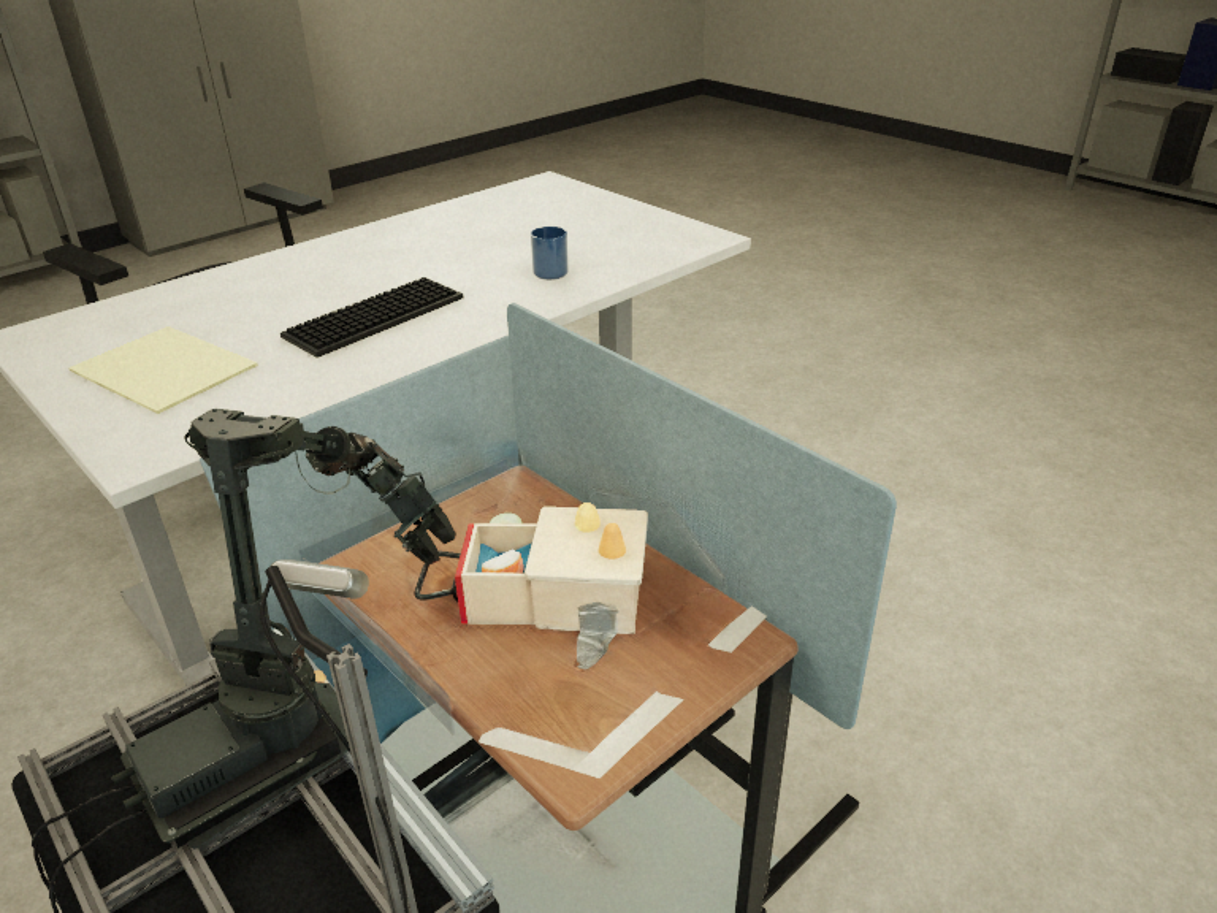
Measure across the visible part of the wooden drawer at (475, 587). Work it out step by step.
Real span ≈ 13.9 cm
Edges: (475, 523), (475, 624)
Span in the image = 624 - 523 = 101 px
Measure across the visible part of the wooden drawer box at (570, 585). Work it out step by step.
Real span ≈ 13.9 cm
Edges: (531, 581), (638, 592)
Span in the image = √((638 - 531)² + (592 - 581)²) = 108 px
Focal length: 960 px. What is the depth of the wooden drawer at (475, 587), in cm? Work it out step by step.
Distance from the camera = focal length · real span / span in the image = 960 · 13.9 / 101 = 132.1 cm
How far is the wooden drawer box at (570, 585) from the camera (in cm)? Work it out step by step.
Distance from the camera = focal length · real span / span in the image = 960 · 13.9 / 108 = 123.6 cm
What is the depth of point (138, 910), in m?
0.99
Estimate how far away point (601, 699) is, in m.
1.17
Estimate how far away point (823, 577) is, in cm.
118.5
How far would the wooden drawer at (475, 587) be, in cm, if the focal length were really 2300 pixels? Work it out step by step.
Distance from the camera = focal length · real span / span in the image = 2300 · 13.9 / 101 = 316.5 cm
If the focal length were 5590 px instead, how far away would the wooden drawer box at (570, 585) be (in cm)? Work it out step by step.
Distance from the camera = focal length · real span / span in the image = 5590 · 13.9 / 108 = 719.5 cm
